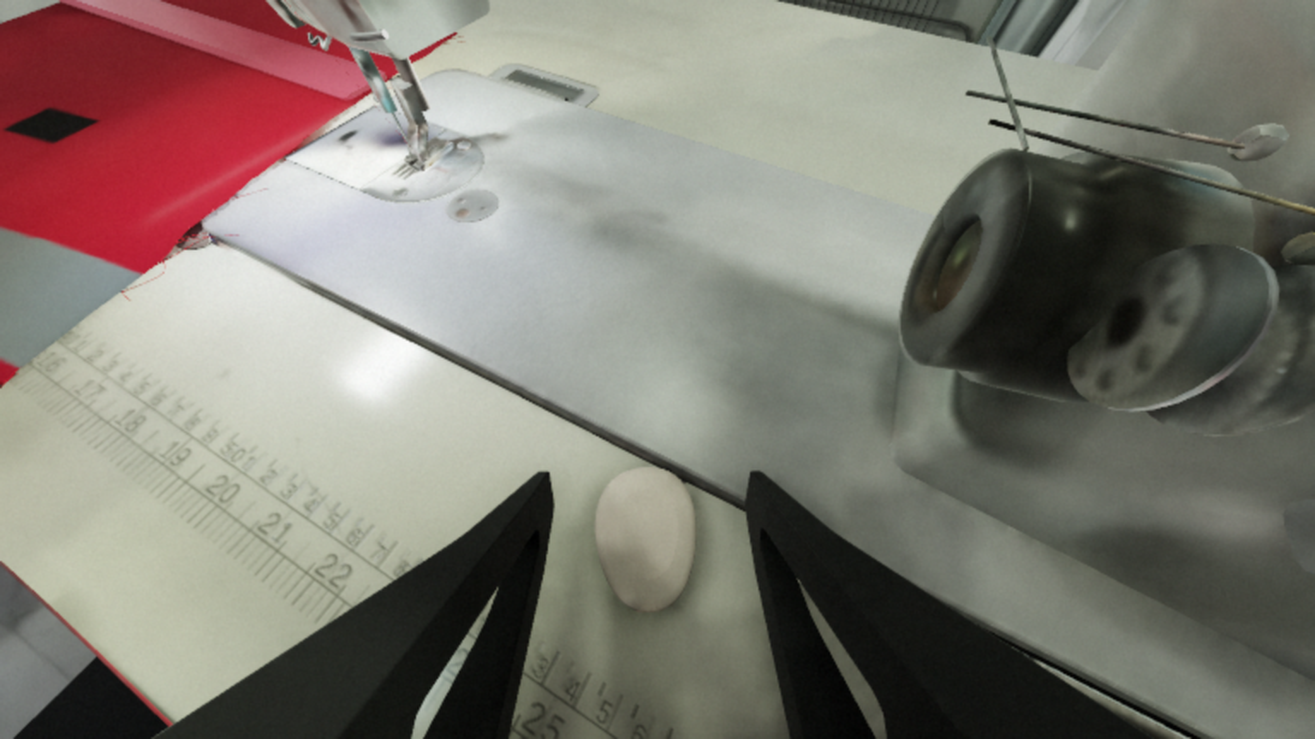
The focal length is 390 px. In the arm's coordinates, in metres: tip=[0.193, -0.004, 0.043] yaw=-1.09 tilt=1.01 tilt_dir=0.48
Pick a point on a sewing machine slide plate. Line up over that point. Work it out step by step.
Sewing machine slide plate: pixel (367, 132)
Where the gripper would land: (649, 498)
Gap right in the picture ≈ -0.162 m
Gap up in the picture ≈ 0.204 m
Picture right, in the arm's axes = (cos(yaw), sin(yaw)) = (cos(-1.09), sin(-1.09)) = (0.462, -0.887)
Picture up, in the arm's axes = (-sin(yaw), cos(yaw)) = (0.887, 0.462)
Move = gap right × picture right + gap up × picture up = -0.162 × (0.462, -0.887) + 0.204 × (0.887, 0.462) = (0.106, 0.238) m
Goal = tip + move = (0.193, -0.004) + (0.106, 0.238) = (0.299, 0.234) m
Length of the move = √(0.106² + 0.238²) = 0.261 m
Lined up to begin with (within 0.02 m)? 0.261 ≥ 0.02, so no
